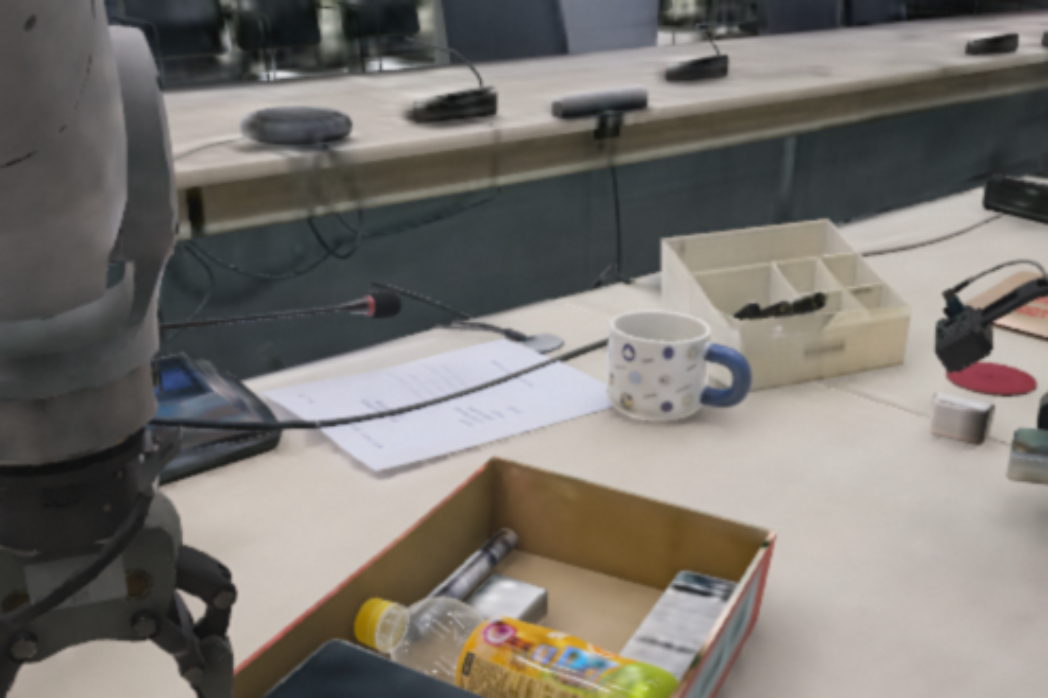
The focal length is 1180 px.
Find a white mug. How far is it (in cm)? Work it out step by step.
Position in the image: (673, 351)
Edges: (606, 364), (748, 364)
Span in the image = 748 - 606 = 142 px
Actual span ~ 13.4 cm
Depth = focal length * actual span / span in the image = 1180 * 13.4 / 142 = 111.4 cm
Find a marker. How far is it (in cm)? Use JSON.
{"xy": [461, 580], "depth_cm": 82.6}
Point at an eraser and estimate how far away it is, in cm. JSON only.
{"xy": [1042, 465], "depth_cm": 94.4}
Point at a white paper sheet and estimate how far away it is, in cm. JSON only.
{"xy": [546, 387], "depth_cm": 119.9}
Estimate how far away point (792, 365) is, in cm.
121.7
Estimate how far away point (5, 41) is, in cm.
21.7
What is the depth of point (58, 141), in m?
0.255
